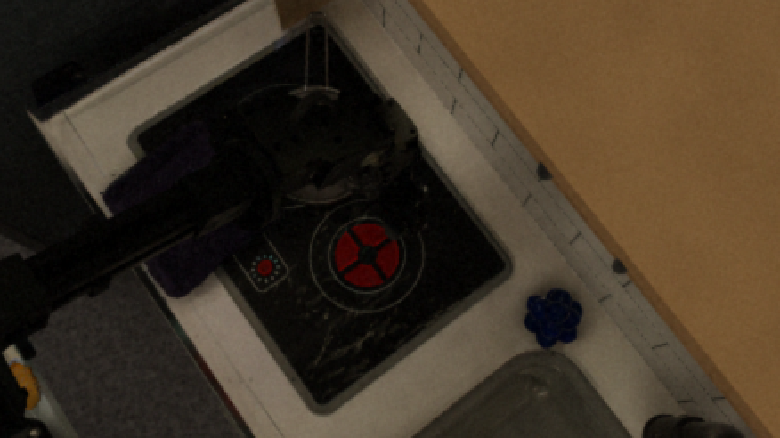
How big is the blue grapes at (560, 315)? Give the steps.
Physical span ≈ 4.7 cm
Opposite edges: (525, 326), (582, 309)
Span in pixels = √((582 − 525)² + (326 − 309)²) = 59 px
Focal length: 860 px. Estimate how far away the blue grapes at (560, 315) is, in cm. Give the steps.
Distance from the camera = focal length × physical span / span in pixels = 860 × 4.7 / 59 = 68.5 cm
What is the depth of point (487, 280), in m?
0.69
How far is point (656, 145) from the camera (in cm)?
27.3
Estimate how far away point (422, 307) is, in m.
0.68
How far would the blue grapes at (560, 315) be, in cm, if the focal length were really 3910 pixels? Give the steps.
Distance from the camera = focal length × physical span / span in pixels = 3910 × 4.7 / 59 = 311.5 cm
